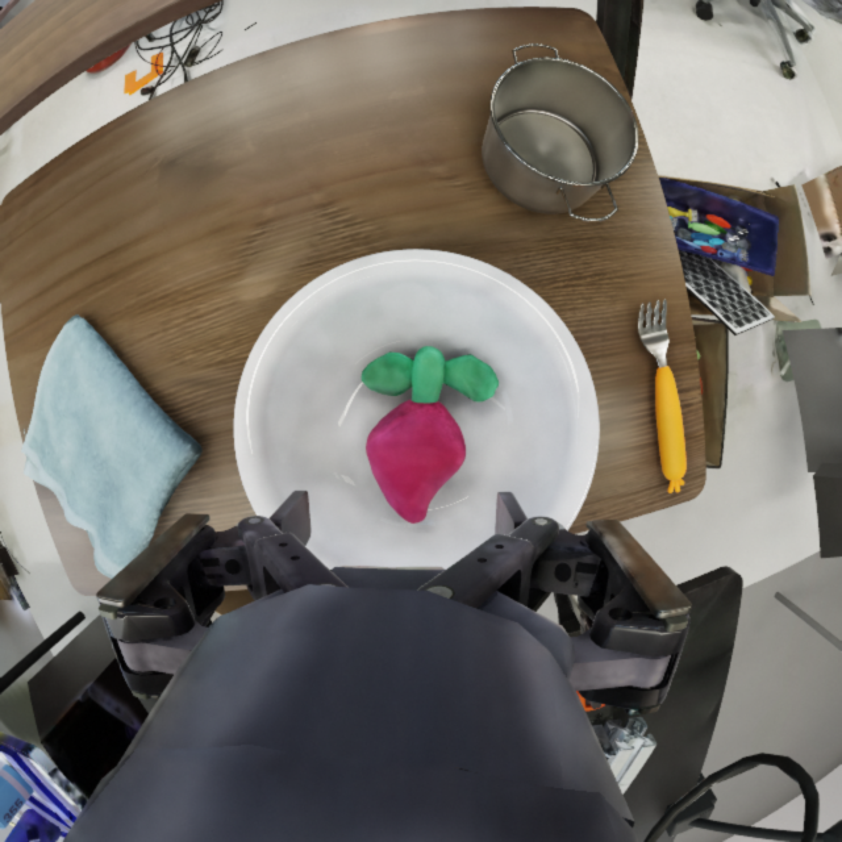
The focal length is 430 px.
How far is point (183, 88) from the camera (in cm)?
25.9
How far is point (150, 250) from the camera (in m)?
0.28
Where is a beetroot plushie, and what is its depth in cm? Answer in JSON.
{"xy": [405, 455], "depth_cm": 25.6}
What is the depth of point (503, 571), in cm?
10.0
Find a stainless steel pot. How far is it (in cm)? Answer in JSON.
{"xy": [572, 134], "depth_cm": 26.6}
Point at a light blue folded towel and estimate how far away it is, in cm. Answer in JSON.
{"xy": [120, 437], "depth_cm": 27.8}
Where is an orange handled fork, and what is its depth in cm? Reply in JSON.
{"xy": [675, 447], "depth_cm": 28.4}
